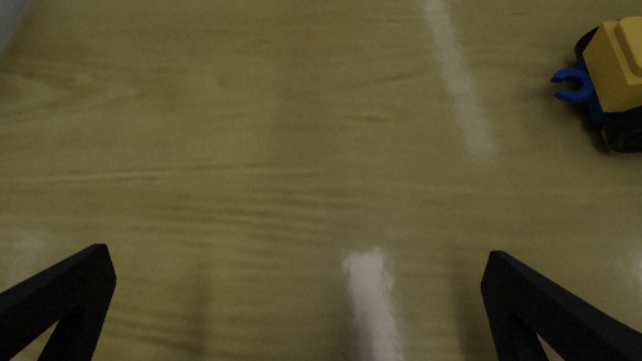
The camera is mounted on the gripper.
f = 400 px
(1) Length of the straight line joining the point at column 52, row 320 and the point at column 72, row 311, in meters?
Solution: 0.012 meters
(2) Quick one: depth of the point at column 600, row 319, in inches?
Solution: 3.0 inches
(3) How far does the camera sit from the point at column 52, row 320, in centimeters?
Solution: 8.4 centimeters
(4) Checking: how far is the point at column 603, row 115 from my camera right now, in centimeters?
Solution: 16.6 centimeters
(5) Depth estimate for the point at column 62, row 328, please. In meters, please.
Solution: 0.095 meters
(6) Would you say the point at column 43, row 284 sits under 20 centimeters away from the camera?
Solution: Yes
